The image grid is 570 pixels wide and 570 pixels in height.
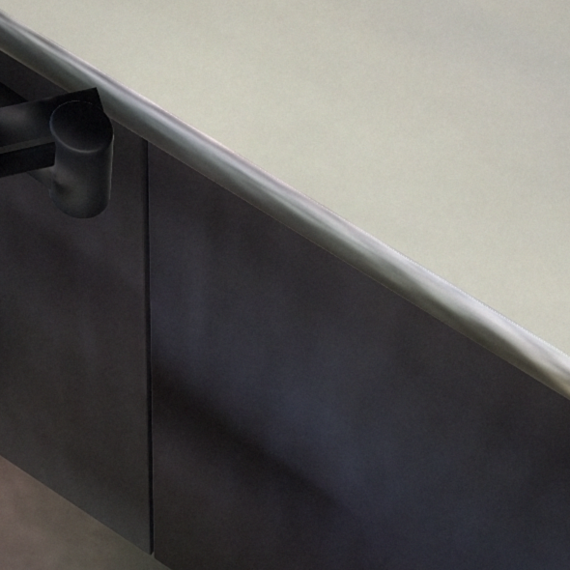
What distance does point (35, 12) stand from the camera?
0.858 metres

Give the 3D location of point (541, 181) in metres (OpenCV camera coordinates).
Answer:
(0.123, -0.050, 0.833)

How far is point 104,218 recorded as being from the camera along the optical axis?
39.75 inches

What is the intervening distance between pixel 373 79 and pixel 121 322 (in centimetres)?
33.3

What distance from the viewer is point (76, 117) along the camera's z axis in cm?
61.0

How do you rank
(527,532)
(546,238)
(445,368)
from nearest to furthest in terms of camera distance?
1. (546,238)
2. (445,368)
3. (527,532)

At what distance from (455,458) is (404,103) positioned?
233 mm

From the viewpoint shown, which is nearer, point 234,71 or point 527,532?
point 234,71

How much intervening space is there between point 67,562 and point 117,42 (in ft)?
2.830

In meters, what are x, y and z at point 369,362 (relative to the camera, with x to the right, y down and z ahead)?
(0.046, 0.043, 0.949)

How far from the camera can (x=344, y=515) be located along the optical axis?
1157mm

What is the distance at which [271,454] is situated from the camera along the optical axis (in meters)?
1.148

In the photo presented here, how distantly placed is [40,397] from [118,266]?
0.327 meters

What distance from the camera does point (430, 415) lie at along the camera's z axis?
3.137 ft

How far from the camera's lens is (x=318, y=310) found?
0.936 m

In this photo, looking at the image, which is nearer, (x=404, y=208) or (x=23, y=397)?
(x=404, y=208)

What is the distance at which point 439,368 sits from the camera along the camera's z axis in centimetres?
90.5

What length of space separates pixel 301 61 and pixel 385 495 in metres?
0.339

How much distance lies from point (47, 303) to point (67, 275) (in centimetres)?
6.8

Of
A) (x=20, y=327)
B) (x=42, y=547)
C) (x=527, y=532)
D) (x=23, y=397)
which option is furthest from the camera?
(x=42, y=547)

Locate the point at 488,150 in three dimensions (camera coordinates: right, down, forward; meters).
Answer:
(0.099, -0.065, 0.839)

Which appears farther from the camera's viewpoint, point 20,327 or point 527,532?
point 20,327

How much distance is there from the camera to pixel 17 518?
163.5cm
